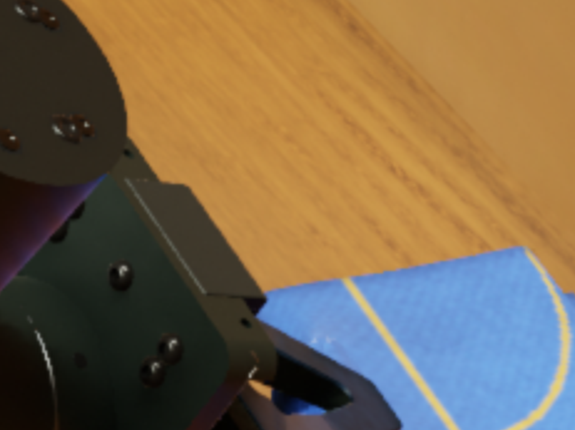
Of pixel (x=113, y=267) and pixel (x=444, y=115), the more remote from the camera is pixel (x=444, y=115).
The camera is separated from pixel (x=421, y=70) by 100.9 centimeters.
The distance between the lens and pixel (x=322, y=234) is 96.8 centimeters.
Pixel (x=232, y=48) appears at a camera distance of 101.8 centimeters.
